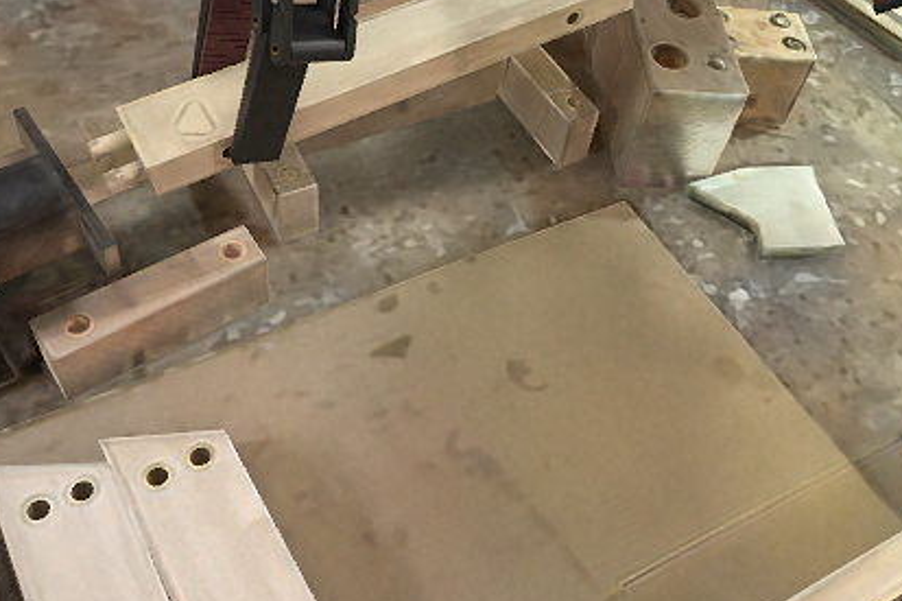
A ruler laid along the wooden block at (68, 342) would read about 106 millimeters.
A string stretched from the pale wooden slat at (481, 18) to the wooden block at (68, 342) would measure 250 millimeters.
The real width of the wooden block at (68, 342) is roughly 41 millimeters.
The pale wooden slat at (481, 18) sits 487 millimeters from the camera.
